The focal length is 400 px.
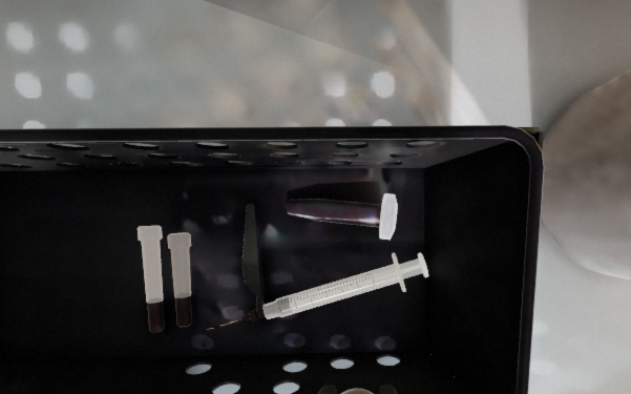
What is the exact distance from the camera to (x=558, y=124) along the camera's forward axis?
0.21 m

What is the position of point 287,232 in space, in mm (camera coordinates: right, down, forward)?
(-14, 22, 225)

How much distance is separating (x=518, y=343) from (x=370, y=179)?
0.12m

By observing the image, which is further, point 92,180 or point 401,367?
point 92,180

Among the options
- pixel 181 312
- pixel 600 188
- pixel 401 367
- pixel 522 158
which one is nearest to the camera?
pixel 522 158

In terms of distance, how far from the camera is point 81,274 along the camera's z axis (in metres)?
0.23

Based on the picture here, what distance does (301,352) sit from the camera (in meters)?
0.22

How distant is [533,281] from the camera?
5.16 inches

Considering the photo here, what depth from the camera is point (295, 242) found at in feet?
0.73

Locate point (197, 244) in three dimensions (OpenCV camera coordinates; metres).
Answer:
(-0.063, 0.028, 0.229)

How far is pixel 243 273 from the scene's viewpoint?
225 mm

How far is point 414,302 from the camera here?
21.5 cm

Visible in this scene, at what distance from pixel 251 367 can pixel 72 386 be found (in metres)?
0.09

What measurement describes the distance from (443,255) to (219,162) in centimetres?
12.2

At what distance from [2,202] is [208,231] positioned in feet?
0.37

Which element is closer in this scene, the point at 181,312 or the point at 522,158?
the point at 522,158

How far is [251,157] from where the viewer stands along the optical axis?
191 mm
